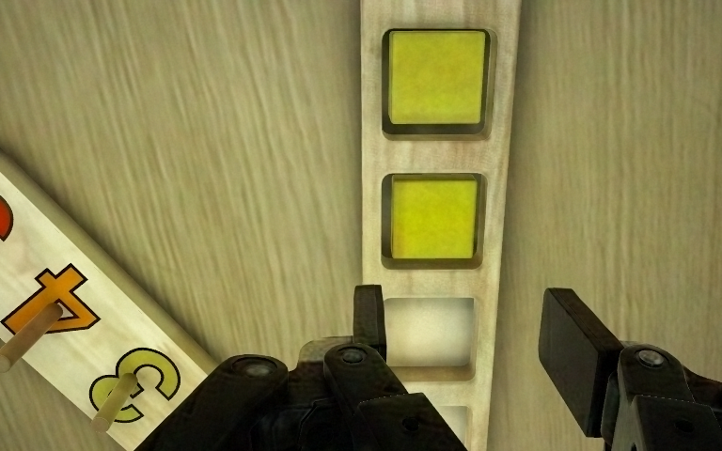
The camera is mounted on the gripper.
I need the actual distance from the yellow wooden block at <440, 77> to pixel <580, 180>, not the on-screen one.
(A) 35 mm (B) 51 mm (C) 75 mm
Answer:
(C) 75 mm
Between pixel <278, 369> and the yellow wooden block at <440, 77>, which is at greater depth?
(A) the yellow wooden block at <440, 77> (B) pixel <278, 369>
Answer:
(A) the yellow wooden block at <440, 77>
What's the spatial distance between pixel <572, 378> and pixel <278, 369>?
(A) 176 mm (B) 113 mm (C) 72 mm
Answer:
(C) 72 mm
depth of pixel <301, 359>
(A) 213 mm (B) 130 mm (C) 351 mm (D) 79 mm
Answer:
(B) 130 mm
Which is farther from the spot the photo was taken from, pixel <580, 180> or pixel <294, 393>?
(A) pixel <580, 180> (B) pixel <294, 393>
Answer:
(A) pixel <580, 180>
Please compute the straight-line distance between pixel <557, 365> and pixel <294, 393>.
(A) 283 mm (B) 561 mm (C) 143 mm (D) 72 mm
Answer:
(D) 72 mm
